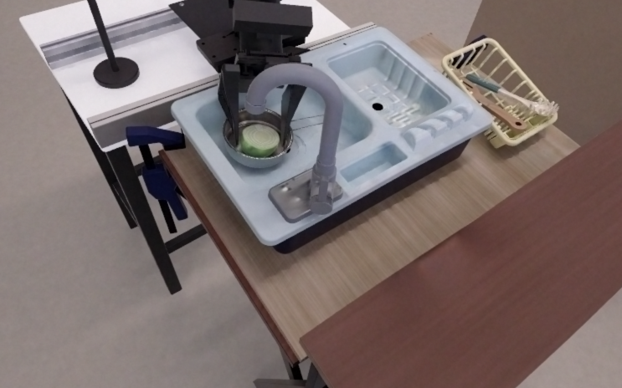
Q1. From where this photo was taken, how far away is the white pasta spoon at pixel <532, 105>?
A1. 0.726 m

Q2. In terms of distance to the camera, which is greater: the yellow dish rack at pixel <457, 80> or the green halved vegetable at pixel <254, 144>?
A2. the yellow dish rack

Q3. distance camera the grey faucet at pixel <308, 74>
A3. 0.390 m

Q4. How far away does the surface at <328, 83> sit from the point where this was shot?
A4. 0.398 m

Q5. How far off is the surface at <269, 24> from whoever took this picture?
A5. 0.505 m

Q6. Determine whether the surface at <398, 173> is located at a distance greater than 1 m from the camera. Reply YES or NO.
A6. NO

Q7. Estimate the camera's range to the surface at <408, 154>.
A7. 0.590 m

